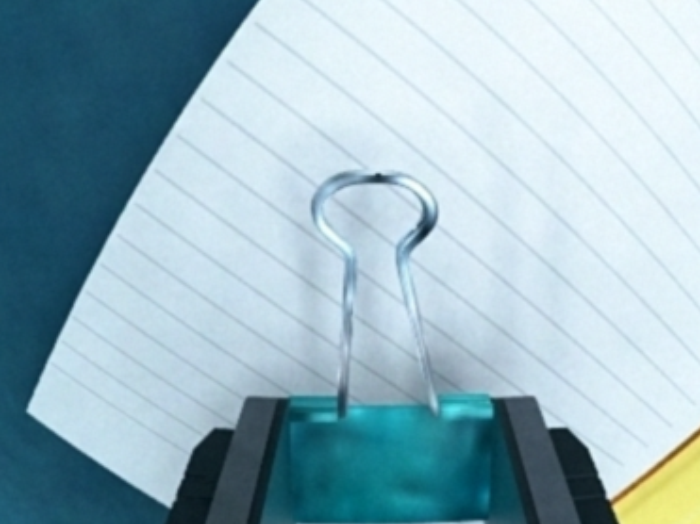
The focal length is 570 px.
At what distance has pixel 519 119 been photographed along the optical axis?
0.09 meters

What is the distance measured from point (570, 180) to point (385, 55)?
0.04 m

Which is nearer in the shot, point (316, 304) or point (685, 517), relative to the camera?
point (316, 304)

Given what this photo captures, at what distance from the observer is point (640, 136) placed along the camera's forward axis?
9.3 cm

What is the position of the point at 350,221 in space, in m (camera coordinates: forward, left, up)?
(0.103, 0.000, 0.007)

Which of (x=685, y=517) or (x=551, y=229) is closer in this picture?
(x=551, y=229)

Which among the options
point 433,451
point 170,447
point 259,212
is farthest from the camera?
point 170,447

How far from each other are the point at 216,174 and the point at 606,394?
95mm

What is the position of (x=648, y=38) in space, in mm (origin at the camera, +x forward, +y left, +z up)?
(86, -52, 40)

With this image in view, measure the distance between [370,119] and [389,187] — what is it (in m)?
0.01

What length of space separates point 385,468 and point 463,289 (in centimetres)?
3.9

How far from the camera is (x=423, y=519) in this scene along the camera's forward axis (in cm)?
8.2

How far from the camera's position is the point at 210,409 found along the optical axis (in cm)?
12.3

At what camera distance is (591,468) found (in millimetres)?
72

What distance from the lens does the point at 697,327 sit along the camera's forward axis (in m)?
0.11

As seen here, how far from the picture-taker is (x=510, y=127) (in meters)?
0.09

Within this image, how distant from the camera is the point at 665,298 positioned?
0.11 meters
